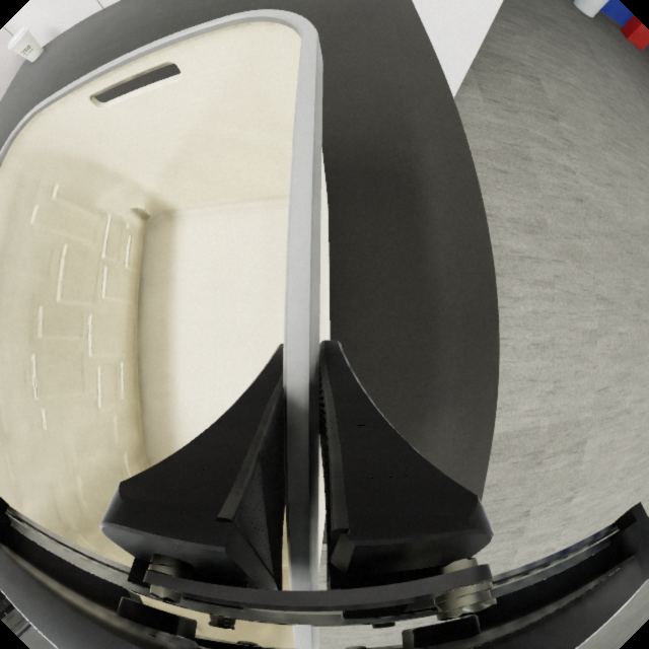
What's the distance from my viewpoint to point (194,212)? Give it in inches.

11.5 in

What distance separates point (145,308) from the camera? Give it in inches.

11.5 in

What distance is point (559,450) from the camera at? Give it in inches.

39.3 in

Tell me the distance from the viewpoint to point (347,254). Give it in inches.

11.8 in

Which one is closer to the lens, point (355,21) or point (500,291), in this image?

point (355,21)

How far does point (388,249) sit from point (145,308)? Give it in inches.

10.6 in

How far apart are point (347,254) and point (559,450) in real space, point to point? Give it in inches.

55.6 in

